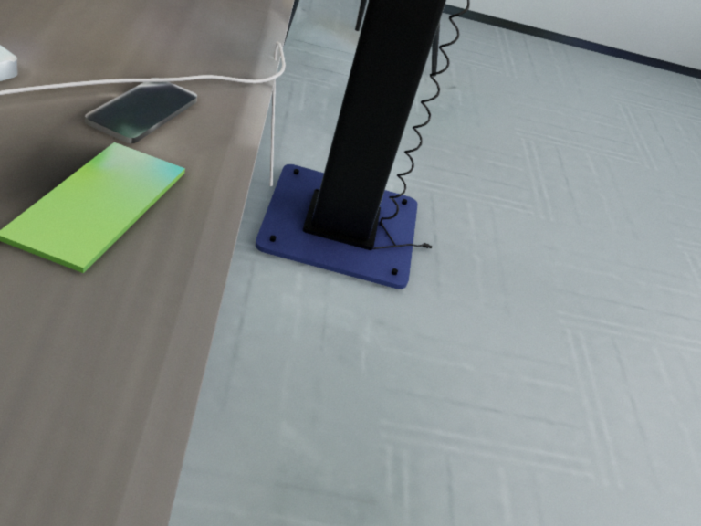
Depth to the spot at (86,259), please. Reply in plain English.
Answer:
The camera is separated from the spot at (86,259) by 32.1 inches.
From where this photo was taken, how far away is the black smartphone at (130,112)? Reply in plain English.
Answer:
The range from the camera to the black smartphone at (130,112) is 40.8 inches.
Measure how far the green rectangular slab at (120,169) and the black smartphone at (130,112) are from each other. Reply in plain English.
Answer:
Straight-line distance, the green rectangular slab at (120,169) to the black smartphone at (130,112): 5.1 inches.
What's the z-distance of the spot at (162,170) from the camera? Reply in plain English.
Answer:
Along the camera's viewing axis, the spot at (162,170) is 37.8 inches out.
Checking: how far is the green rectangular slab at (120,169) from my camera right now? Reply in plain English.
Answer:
Seen from the camera, the green rectangular slab at (120,169) lies at a depth of 37.1 inches.
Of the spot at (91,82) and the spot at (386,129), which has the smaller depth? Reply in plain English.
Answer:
Of the spot at (91,82) and the spot at (386,129), the shallower in depth is the spot at (91,82).
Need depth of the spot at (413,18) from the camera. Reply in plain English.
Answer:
The camera depth at the spot at (413,18) is 69.1 inches.
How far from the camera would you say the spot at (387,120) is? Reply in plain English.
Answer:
The spot at (387,120) is at a depth of 75.6 inches.
